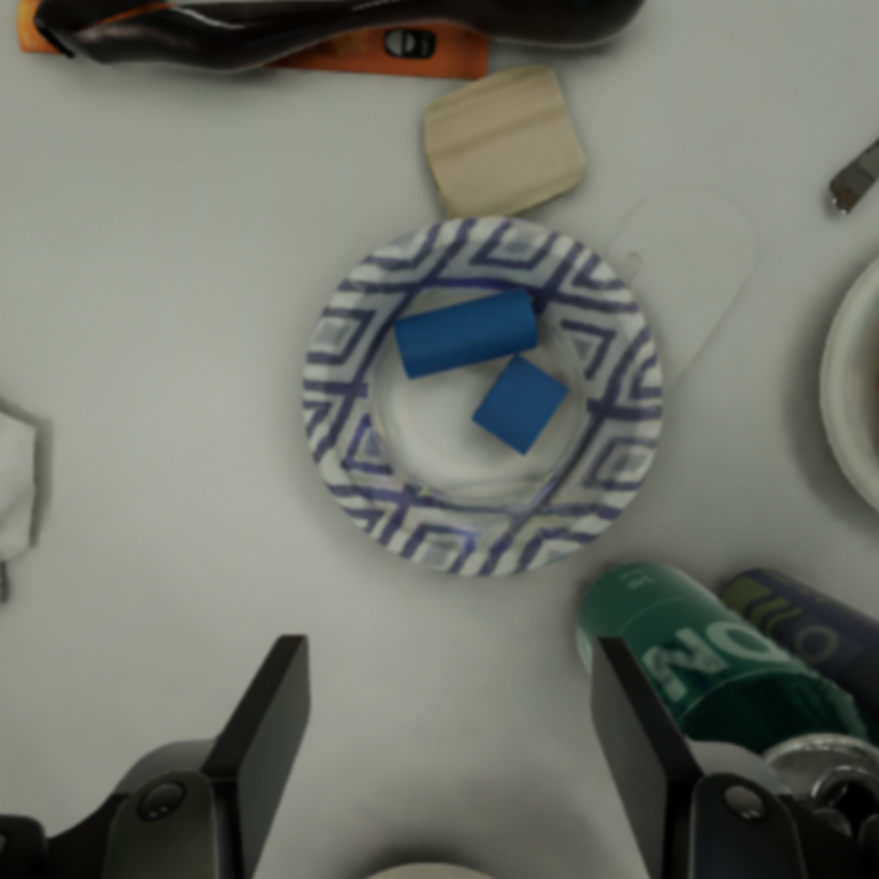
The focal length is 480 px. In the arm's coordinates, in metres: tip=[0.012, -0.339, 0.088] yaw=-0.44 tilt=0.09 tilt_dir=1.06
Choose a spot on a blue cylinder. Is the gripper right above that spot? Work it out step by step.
Blue cylinder: pixel (496, 323)
Spot straight below the gripper: (450, 547)
Gap right in the picture ≈ 0.020 m
Gap up in the picture ≈ 0.094 m
Picture right, in the arm's axes = (cos(yaw), sin(yaw)) = (cos(-0.44), sin(-0.44)) = (0.905, -0.426)
Picture up, in the arm's axes = (-sin(yaw), cos(yaw)) = (0.426, 0.905)
Move = gap right × picture right + gap up × picture up = 0.020 × (0.905, -0.426) + 0.094 × (0.426, 0.905) = (0.058, 0.077) m
Goal = tip + move = (0.012, -0.339) + (0.058, 0.077) = (0.070, -0.262) m
Length of the move = √(0.058² + 0.077²) = 0.096 m
Lined up (within 0.02 m)? 0.096 ≥ 0.02, so no
